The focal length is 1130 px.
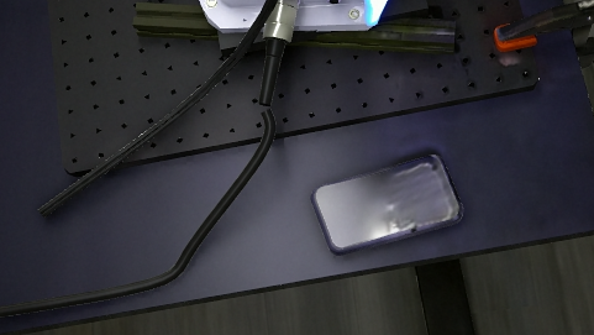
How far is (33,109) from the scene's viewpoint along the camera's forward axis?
43.77 inches

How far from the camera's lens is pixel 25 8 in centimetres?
115.3

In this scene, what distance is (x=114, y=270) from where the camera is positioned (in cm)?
104.6

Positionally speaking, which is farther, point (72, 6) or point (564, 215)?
point (72, 6)

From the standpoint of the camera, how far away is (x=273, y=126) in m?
1.019

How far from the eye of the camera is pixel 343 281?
6.392 ft

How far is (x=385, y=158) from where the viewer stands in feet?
3.475

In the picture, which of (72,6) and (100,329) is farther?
(100,329)

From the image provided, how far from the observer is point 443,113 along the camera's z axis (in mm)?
1070

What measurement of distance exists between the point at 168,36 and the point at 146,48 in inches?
1.00

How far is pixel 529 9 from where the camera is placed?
1099mm

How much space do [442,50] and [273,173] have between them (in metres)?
0.198

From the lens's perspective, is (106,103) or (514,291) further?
(514,291)

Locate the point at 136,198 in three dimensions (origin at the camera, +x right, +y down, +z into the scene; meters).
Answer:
(-0.152, 0.029, 1.069)

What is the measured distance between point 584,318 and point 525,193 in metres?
0.927

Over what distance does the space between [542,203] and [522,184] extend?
0.025m

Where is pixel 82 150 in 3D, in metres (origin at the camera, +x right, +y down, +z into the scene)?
(-0.205, -0.016, 1.078)
